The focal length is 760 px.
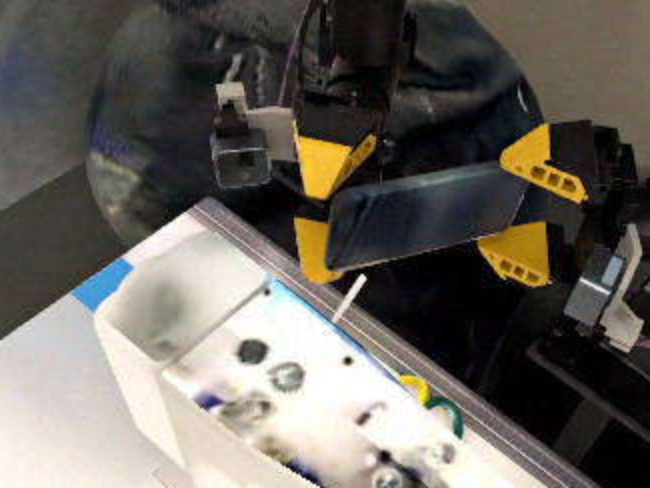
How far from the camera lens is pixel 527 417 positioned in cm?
164.7

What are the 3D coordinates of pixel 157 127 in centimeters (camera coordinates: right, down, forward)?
(-27.7, -19.6, 136.3)

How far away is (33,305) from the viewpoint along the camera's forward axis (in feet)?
5.989

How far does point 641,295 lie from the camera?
0.736m

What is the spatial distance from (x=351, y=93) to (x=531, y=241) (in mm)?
185

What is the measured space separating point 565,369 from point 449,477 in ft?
1.133

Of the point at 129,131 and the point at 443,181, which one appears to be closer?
the point at 443,181

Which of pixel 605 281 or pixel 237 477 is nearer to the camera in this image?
pixel 605 281

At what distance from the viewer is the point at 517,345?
1.769 metres

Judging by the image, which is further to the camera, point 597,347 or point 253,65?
point 253,65

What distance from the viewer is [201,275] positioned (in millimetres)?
669

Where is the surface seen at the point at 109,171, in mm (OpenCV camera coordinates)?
(-360, -122, 1380)

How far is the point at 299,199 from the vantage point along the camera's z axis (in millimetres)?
1229

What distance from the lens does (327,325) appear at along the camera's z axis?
64.6 cm

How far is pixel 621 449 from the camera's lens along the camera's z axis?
159.7 centimetres

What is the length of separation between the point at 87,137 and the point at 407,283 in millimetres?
685

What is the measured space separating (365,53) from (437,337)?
2.035 feet
